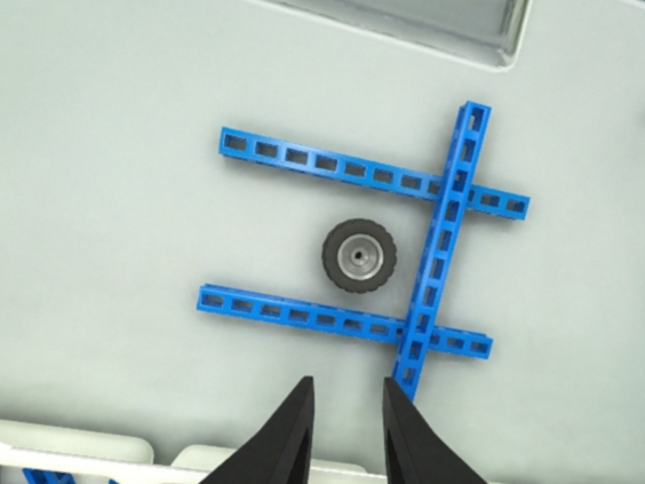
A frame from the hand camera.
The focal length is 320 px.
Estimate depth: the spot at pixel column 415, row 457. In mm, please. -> 57 mm
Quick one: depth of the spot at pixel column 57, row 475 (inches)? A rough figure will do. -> 5 in
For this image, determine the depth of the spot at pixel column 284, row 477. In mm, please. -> 63 mm
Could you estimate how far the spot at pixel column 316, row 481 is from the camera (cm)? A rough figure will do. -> 12 cm
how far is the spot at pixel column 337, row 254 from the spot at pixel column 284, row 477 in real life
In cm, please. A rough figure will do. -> 8 cm
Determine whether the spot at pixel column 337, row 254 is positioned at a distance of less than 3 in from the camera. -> no
